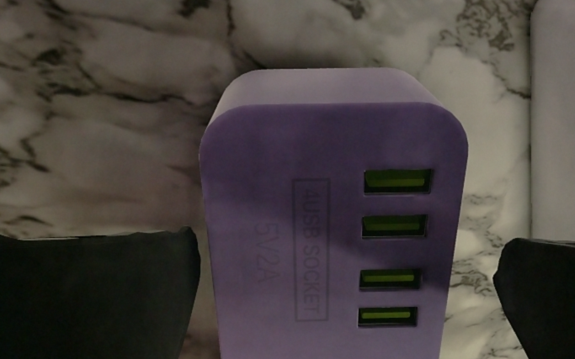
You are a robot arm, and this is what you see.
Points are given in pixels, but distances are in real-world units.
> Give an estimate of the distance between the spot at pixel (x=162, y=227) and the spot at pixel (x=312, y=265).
approx 4 centimeters
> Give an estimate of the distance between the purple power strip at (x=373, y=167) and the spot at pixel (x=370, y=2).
approx 5 centimeters
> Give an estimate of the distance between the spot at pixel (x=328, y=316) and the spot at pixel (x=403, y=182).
approx 3 centimeters
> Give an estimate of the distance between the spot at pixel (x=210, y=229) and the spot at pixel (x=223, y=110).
approx 2 centimeters
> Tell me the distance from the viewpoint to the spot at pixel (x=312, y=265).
Around 9 centimeters.
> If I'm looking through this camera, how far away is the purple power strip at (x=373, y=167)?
Close to 8 centimeters.
